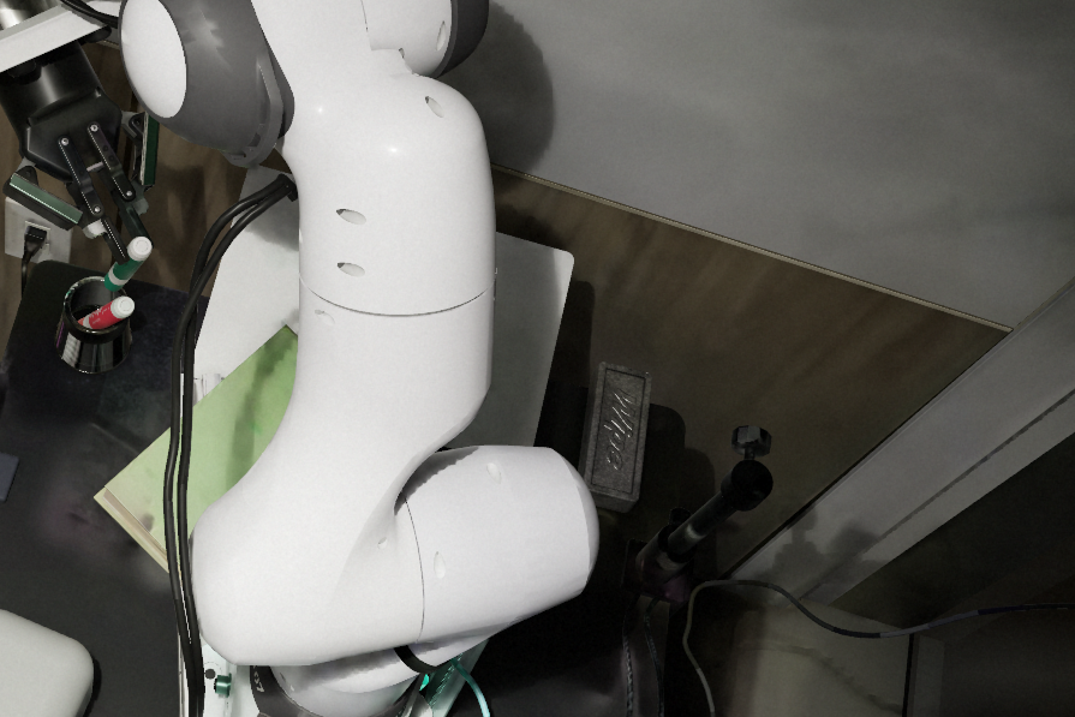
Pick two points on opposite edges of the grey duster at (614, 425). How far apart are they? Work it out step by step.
Real span ≈ 13.0 cm
Edges: (605, 507), (622, 365)
Span in pixels = √((622 - 605)² + (507 - 365)²) = 143 px
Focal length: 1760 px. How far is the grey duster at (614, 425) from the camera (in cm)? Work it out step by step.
Distance = focal length · real span / span in pixels = 1760 · 13.0 / 143 = 160.0 cm
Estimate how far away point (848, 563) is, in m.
2.42
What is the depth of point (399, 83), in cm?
92.9
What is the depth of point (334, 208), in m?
0.92
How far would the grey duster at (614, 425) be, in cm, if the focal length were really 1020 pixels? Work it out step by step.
Distance = focal length · real span / span in pixels = 1020 · 13.0 / 143 = 92.7 cm
